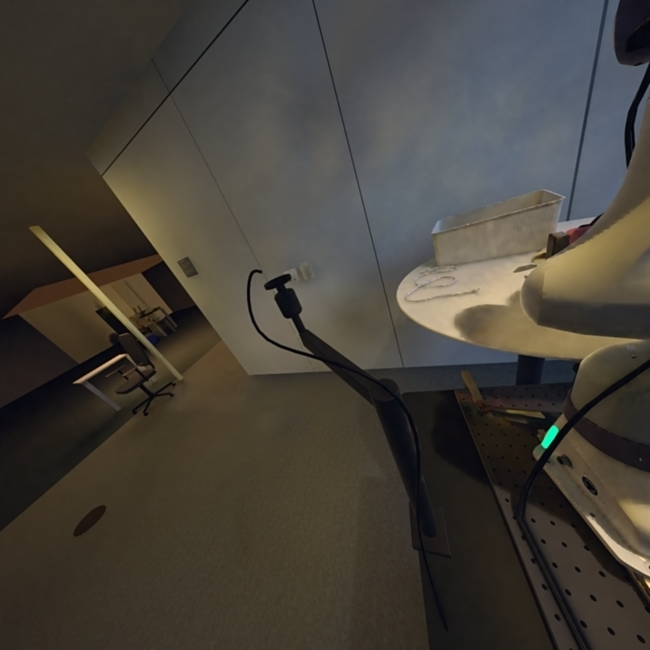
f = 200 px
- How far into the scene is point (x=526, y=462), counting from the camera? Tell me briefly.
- I'd say 40.8 cm.
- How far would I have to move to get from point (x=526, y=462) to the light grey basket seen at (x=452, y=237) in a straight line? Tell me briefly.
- roughly 77.3 cm
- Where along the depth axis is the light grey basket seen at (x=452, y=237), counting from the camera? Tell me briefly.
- That's 81.9 cm.
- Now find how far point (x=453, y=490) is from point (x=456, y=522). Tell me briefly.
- Roughly 5.2 cm.
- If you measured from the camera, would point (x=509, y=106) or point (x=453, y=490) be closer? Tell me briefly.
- The nearer one is point (x=453, y=490).
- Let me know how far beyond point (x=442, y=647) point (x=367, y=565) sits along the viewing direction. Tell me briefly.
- It's 67.9 cm deeper.
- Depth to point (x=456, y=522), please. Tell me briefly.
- I'd estimate 38.0 cm.
